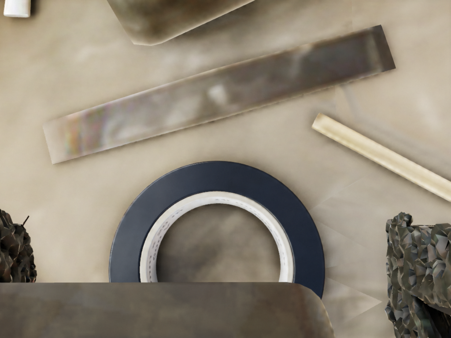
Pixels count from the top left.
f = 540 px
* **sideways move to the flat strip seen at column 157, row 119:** Left by 17 millimetres.
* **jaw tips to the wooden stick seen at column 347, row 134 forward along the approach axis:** 55 millimetres.
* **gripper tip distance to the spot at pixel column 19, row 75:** 94 millimetres.
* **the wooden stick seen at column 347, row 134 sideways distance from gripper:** Right by 40 millimetres.
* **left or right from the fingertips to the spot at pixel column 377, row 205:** Right.
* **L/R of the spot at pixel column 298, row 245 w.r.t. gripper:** Right.
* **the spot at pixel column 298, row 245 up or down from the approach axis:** Down.
